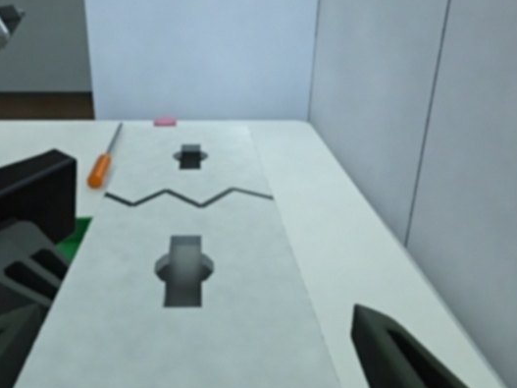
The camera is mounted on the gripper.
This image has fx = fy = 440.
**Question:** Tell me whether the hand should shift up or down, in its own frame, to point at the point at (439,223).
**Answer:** Move down.

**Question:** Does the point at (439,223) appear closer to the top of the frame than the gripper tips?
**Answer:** Yes.

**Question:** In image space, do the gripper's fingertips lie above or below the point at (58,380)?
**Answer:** The gripper's fingertips appear above the point at (58,380) in the photo.

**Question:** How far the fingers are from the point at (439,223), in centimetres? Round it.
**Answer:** It measures 34 cm.

